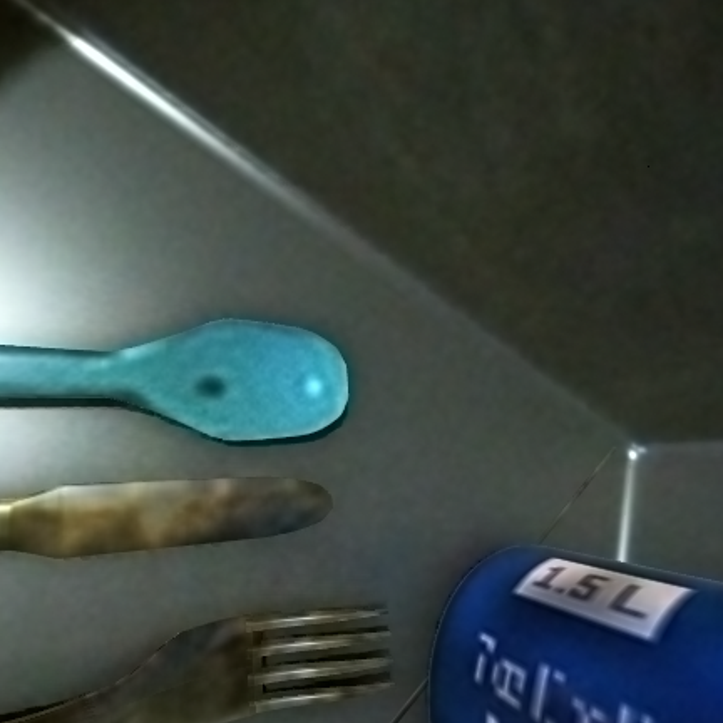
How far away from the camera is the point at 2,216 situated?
0.089m

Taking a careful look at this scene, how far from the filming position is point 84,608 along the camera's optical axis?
7.5 cm

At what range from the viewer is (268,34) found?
0.106 metres

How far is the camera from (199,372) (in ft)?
0.336

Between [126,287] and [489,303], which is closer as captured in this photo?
[126,287]

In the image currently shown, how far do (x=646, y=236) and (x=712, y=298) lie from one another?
0.105ft

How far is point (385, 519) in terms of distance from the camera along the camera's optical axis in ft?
0.427

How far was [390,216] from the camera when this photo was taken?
5.71 inches

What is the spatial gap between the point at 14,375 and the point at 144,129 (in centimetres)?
9.3

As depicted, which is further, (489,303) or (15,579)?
(489,303)

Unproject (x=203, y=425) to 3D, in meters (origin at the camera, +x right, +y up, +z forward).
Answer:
(-0.048, -0.020, 0.098)

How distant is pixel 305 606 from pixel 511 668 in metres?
0.057

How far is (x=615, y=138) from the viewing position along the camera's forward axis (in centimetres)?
11.0

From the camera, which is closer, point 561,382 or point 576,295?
point 576,295

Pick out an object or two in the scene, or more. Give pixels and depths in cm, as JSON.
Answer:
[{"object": "fork", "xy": [166, 692], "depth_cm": 7.6}, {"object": "teal spoon", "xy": [260, 392], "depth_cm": 11.3}, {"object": "table knife", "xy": [184, 523], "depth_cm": 9.1}]

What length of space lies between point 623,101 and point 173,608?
0.545 feet

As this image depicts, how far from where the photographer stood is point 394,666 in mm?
117

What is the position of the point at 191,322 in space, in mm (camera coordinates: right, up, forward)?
(-57, 12, 111)
